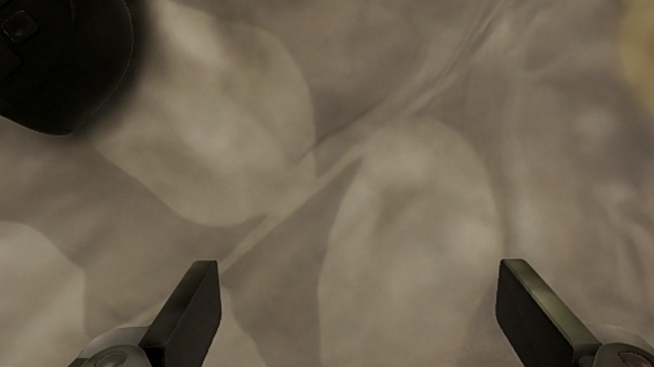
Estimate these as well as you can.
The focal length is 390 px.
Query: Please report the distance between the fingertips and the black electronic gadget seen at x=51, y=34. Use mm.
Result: 149mm
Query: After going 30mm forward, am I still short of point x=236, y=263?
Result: yes
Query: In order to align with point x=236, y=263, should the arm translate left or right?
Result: left
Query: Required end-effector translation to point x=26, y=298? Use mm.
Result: 152mm to the left, then 42mm down, then 43mm forward
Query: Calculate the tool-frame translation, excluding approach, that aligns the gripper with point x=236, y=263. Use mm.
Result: 53mm to the left, then 24mm down
